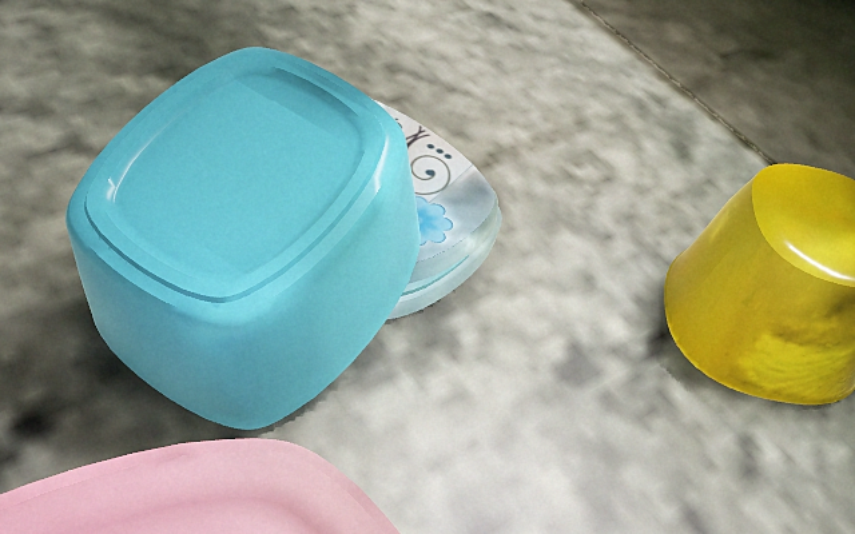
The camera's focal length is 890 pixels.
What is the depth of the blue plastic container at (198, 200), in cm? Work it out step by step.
Actual span ≈ 14.0 cm
Edge pixels: (127, 364), (372, 98)
Apparent span = √((372 − 127)² + (364 − 98)²) = 362 px
Depth = focal length × actual span ÷ apparent span = 890 × 14.0 ÷ 362 = 34.4 cm
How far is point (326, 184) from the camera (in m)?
0.32
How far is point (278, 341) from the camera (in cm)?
31.2
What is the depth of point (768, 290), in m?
0.38
